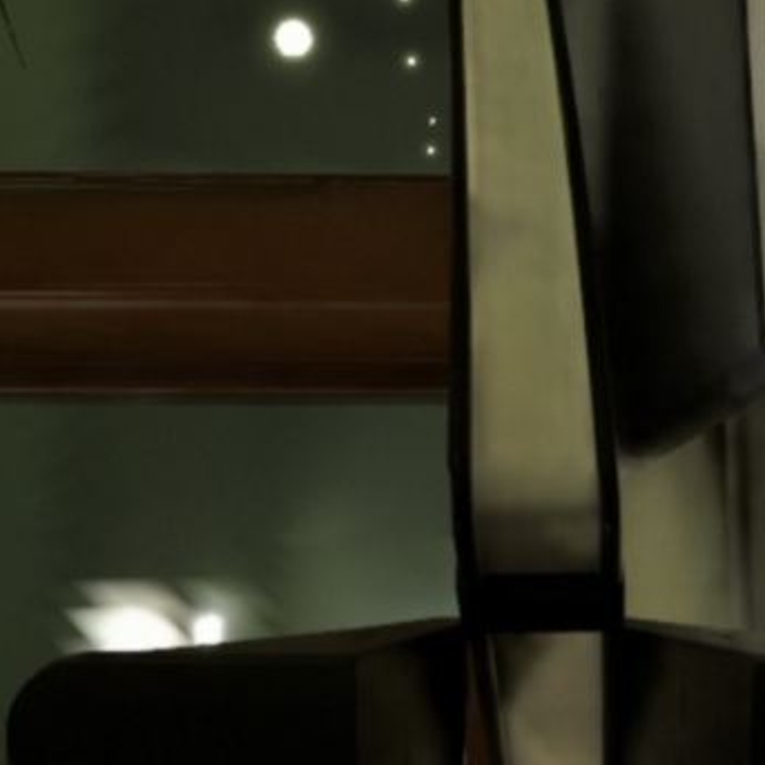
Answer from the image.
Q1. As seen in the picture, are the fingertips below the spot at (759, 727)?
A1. No.

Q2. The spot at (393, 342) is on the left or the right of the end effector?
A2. Left.

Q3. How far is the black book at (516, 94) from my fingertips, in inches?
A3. 3.0 inches.

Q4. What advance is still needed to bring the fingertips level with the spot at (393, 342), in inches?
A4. 7.6 inches.

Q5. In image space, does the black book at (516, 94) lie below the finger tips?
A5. No.

